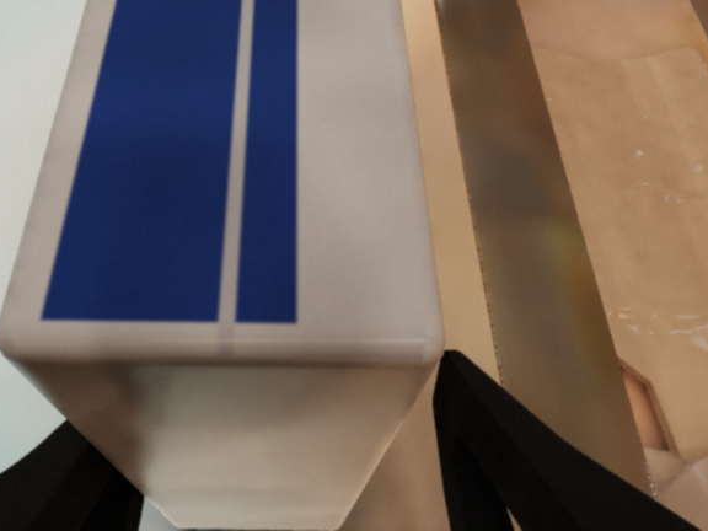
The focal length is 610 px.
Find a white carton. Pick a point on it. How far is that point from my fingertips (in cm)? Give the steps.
Where the fingertips would meet: at (292, 379), depth ≈ 11.6 cm
White carton: at (291, 267), depth ≈ 5.4 cm
Forward = object depth - fingertip depth = 5.4 - 11.6 = -6.2 cm
Right of the fingertips ≈ -0.1 cm
Down from the fingertips ≈ -2.1 cm
Distance = √(forward² + right² + down²) = √((-6.2)² + (-0.1)² + (-2.1)²) = 6.5 cm
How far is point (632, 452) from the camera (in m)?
0.15
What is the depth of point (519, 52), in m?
0.22
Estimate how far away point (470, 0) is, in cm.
23.6
